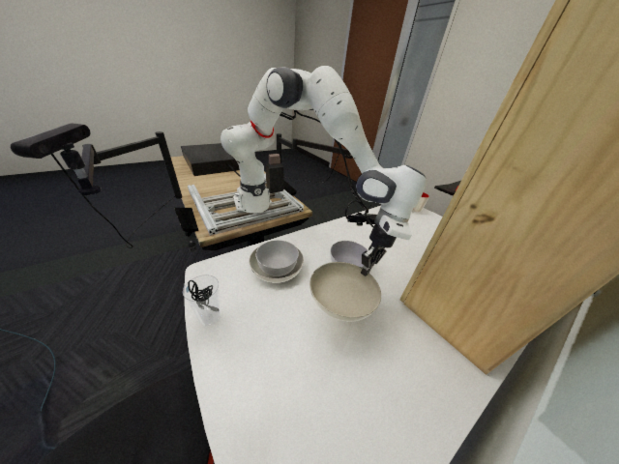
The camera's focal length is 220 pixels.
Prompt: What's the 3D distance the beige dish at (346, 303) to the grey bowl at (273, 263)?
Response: 0.374m

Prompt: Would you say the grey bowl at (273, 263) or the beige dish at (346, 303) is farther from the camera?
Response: The grey bowl

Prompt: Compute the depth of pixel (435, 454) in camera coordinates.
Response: 0.482m

